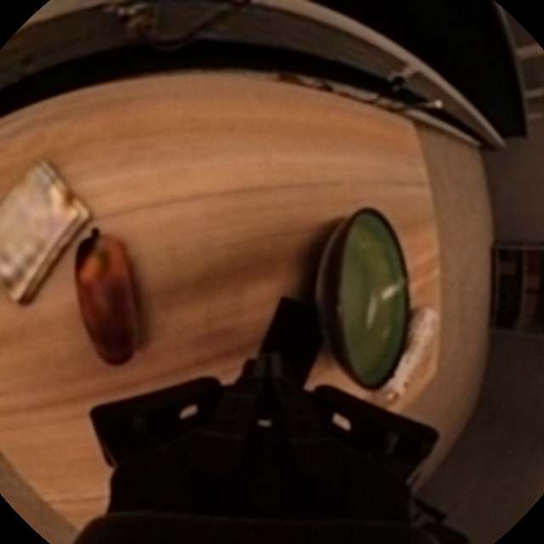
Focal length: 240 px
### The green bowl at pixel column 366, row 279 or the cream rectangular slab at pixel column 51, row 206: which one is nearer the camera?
The cream rectangular slab

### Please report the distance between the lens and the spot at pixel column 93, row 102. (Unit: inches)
6 inches

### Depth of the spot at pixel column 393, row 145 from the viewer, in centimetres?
35 centimetres

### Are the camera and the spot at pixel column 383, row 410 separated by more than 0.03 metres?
Yes

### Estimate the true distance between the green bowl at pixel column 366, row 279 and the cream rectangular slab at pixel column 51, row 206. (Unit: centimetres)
35 centimetres

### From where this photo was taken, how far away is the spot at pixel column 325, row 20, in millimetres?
300 millimetres

